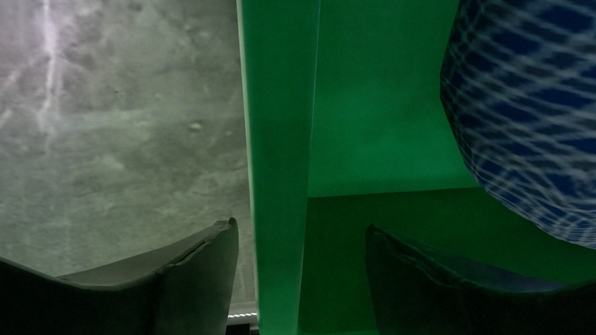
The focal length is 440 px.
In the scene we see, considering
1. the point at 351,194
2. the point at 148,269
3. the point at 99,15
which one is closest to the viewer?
the point at 148,269

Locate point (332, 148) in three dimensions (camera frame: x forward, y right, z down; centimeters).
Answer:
(15.7, 1.2, -0.7)

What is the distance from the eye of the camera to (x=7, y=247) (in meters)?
0.18

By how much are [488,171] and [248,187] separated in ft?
0.29

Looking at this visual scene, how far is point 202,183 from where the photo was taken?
0.551 feet

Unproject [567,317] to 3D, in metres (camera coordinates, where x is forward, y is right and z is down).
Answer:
(0.042, 0.026, 0.014)

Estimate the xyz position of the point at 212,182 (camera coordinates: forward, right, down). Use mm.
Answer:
(168, -33, 6)

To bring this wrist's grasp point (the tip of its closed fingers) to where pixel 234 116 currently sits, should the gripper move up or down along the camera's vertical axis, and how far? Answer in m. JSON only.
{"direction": "up", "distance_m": 0.032}

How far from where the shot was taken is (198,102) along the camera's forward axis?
14.3cm

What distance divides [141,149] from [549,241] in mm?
153

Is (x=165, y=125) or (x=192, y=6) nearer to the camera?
(x=192, y=6)

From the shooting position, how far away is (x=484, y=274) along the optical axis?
71mm

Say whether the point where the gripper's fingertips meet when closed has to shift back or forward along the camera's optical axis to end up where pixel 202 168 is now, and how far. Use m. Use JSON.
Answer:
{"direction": "forward", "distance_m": 0.036}

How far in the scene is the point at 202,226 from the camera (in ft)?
0.61

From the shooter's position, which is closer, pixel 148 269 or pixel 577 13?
pixel 148 269

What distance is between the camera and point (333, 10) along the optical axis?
4.81 inches

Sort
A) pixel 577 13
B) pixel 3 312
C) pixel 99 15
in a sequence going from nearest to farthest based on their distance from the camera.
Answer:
pixel 3 312 → pixel 577 13 → pixel 99 15

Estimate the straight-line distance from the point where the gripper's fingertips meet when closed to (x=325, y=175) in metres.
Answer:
0.04

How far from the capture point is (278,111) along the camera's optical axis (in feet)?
0.24

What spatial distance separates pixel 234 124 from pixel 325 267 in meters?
0.06

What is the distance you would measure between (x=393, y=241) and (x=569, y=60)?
0.06m

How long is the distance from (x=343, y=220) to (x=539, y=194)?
0.228 ft

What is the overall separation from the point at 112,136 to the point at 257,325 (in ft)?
0.51

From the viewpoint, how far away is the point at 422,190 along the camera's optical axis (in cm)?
17.8

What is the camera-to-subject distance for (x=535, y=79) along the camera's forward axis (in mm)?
101

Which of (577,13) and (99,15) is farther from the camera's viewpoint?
(99,15)

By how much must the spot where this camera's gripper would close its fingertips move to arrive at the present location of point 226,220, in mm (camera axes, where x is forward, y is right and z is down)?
(1, -22, 0)
